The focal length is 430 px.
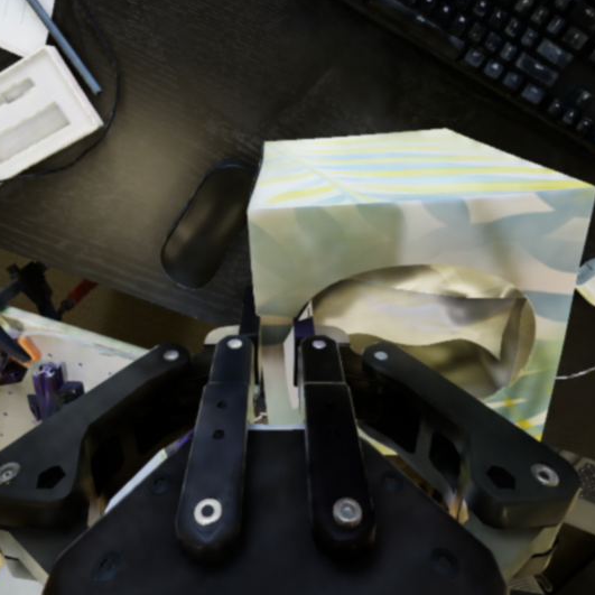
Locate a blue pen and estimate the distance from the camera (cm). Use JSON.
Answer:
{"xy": [83, 73], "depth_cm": 41.5}

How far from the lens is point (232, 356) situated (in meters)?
0.13

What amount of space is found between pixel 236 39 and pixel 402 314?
388mm

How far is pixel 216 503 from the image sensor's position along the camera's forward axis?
0.09 meters

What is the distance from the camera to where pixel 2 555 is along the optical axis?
9.9cm

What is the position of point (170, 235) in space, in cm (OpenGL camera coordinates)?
(-14.4, 7.2, -47.0)

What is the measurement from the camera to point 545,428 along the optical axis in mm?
686

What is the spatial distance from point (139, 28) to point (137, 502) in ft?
1.54

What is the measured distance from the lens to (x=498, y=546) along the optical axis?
9.5 cm

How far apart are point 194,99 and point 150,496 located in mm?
443

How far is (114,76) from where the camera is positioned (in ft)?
1.40

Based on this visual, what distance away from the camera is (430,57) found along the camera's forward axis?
431 millimetres

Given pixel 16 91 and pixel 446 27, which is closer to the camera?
pixel 446 27

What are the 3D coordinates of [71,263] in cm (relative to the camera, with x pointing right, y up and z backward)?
(-29.2, 4.5, -53.1)

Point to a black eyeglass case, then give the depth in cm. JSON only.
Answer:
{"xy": [212, 208], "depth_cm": 45.6}

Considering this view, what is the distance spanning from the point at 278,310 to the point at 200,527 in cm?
8.0

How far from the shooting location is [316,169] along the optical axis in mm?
180

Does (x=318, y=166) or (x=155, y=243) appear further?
(x=155, y=243)

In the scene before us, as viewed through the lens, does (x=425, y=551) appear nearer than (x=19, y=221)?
Yes
